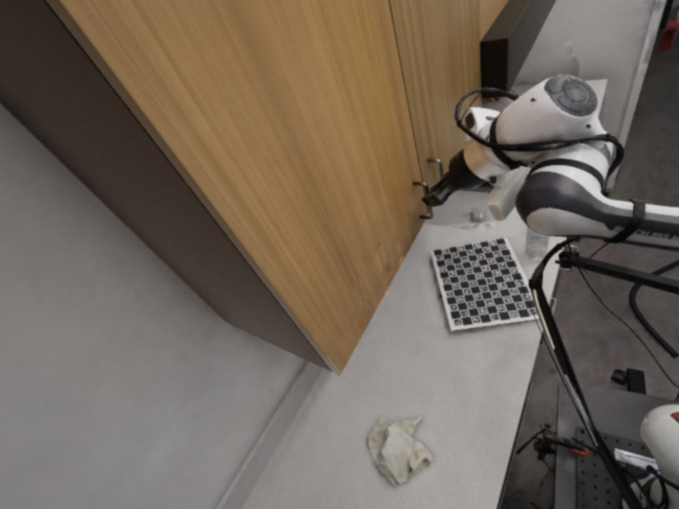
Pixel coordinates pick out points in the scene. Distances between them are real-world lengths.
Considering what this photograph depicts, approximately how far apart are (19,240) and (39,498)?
1.486 ft

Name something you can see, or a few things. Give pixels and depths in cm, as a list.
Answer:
- cream cloth (388, 455): 95.6 cm
- wall cupboard (128, 165): 40.2 cm
- checkerboard calibration board (484, 277): 127.1 cm

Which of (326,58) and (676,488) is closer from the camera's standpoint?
(326,58)

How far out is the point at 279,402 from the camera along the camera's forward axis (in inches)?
43.09

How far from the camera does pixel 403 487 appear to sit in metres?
0.934

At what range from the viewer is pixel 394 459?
3.128 feet

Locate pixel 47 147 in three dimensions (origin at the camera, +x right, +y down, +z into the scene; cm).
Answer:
(-43.3, -15.8, 51.2)

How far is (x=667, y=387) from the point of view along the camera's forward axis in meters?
1.599

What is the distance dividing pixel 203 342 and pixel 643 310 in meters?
2.200

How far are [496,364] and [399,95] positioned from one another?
2.788ft

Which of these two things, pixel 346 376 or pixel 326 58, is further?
pixel 346 376

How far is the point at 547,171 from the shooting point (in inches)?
19.03

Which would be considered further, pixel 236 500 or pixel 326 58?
pixel 236 500

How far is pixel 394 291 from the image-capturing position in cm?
137.6

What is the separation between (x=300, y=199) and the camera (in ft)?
1.569

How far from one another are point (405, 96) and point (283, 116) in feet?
1.108

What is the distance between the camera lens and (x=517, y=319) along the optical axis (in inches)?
44.53

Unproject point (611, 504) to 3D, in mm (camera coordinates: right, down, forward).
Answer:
(646, 595, 821)
